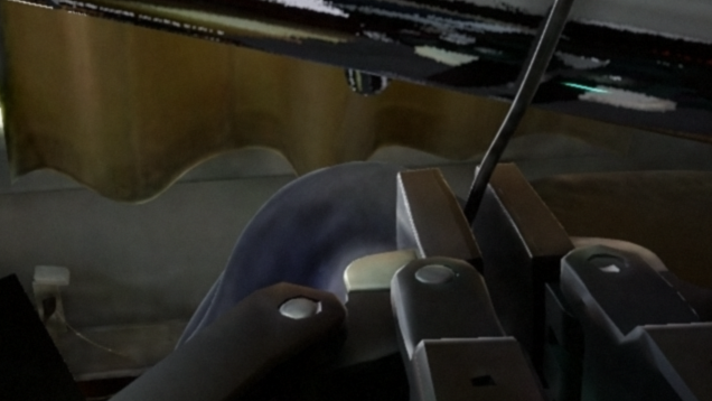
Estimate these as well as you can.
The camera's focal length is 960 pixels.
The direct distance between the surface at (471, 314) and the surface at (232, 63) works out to 133 centimetres.
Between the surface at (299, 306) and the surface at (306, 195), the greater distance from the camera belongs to the surface at (306, 195).
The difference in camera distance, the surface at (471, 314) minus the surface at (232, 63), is -130 centimetres.
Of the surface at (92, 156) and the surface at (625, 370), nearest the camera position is the surface at (625, 370).
